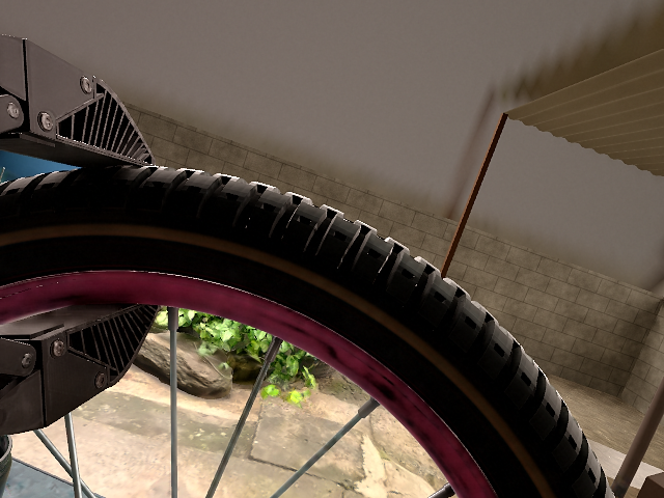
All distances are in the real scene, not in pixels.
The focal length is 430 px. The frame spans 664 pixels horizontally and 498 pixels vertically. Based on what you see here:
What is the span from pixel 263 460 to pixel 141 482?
0.453 metres

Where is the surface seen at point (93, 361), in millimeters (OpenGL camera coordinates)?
(-75, -36, -137)

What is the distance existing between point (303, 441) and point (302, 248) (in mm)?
1955

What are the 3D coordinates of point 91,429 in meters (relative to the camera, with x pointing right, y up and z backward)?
(-0.875, -0.656, -1.582)

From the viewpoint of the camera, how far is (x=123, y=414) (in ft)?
5.810

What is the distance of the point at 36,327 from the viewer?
12.3 cm

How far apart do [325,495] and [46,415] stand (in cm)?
169.1

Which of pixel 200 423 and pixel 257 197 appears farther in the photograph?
pixel 200 423

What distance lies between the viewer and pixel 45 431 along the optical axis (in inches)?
58.49

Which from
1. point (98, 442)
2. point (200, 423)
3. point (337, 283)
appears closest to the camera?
point (337, 283)

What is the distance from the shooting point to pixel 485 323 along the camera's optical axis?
0.160 m

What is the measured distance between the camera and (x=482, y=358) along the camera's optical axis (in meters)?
0.145

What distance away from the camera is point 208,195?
0.504 feet

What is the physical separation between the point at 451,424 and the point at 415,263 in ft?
0.193

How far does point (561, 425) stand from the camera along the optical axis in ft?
0.499

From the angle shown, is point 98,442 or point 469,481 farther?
point 98,442

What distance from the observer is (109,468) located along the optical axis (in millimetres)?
1406
